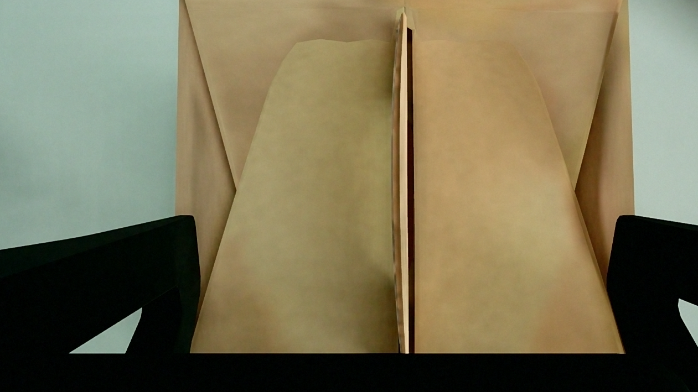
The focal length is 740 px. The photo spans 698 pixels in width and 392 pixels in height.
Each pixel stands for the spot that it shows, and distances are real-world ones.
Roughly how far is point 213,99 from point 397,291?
0.060 metres

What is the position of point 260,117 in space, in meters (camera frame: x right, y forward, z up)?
(-0.018, 0.152, 0.016)

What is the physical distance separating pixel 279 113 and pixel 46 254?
0.081 m

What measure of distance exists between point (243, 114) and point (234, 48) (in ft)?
0.047

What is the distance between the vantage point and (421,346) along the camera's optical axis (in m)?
0.148

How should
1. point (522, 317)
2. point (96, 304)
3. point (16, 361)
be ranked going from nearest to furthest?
point (16, 361)
point (96, 304)
point (522, 317)

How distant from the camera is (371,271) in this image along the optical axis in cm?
14.8

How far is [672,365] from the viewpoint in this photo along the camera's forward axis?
10.7 centimetres

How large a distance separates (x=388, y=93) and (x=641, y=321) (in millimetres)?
67

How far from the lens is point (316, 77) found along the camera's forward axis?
0.153 metres

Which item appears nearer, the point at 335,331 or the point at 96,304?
the point at 96,304

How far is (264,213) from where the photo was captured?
14.9 cm

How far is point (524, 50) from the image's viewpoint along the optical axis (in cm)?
15.4

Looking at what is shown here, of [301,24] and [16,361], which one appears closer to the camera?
[16,361]

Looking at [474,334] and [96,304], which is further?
[474,334]

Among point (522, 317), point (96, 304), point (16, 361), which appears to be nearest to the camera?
point (16, 361)

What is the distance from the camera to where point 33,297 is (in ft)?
0.217

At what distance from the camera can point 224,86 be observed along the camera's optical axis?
0.505 ft

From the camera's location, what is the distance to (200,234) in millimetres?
155

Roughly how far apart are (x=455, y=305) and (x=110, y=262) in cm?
8.1

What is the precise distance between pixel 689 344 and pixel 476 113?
0.205 ft

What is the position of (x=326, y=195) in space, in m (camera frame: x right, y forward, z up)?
(-0.004, 0.149, 0.000)

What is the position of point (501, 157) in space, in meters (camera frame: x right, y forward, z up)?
(0.031, 0.150, 0.008)
